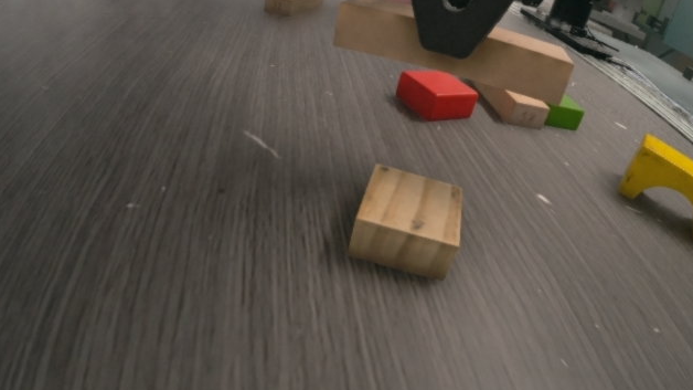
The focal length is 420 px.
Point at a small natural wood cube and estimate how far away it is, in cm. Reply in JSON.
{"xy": [417, 238], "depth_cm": 11.0}
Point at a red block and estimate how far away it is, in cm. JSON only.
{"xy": [444, 99], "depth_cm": 19.8}
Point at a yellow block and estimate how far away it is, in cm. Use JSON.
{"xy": [667, 169], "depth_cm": 17.6}
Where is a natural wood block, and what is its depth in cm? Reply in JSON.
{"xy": [498, 67], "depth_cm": 12.1}
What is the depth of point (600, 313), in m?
0.121
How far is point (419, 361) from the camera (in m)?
0.094
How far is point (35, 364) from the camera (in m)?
0.061
